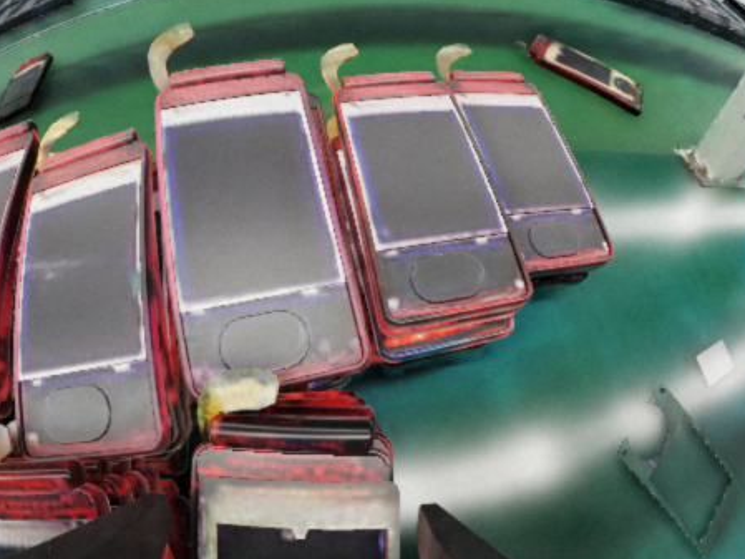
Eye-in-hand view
**fingertips—the red phone near x=546, y=58 distance in cm? Just the number.**
37.1

**How far does the TCP still need to travel forward to reach the level of the phone near x=244, y=206 in cm? Just the number.**
4.0

**Does the direction the gripper faces take it within 3 centimetres of the point at x=437, y=408?**
no

**Follow the gripper's pointing line: does it get within 5 centimetres of the phone near x=244, y=206?**
no

**Is the arm lined up on the point at x=384, y=276, give or take 3 centimetres?**
no

**Left or right: which way must the jaws travel to line up with the white post near x=730, y=161?**
right

**How much does the wrist need to advance for the fingertips to be even with the white post near x=730, y=161 in cm? Just the number.**
13.5

